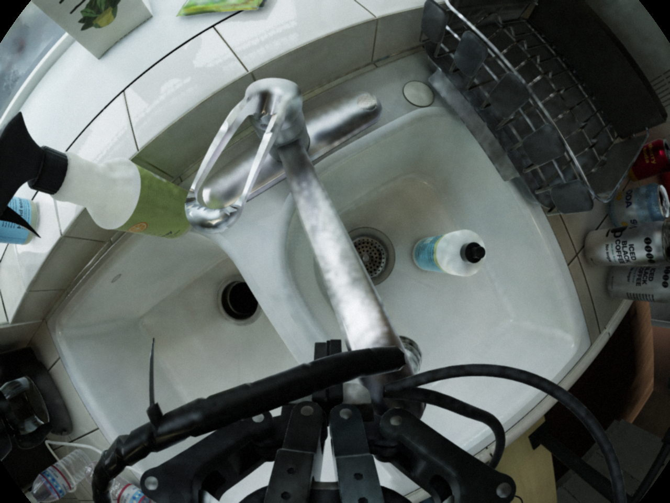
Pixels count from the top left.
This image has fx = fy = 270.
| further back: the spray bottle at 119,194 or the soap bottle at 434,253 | The soap bottle |
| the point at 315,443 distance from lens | 3 inches |
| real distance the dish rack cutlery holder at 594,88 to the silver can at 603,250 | 12 inches |
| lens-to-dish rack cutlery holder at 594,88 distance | 10 inches |
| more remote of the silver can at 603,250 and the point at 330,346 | The silver can at 603,250 |
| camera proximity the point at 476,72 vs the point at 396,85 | The point at 476,72 |
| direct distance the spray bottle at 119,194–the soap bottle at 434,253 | 15 inches |
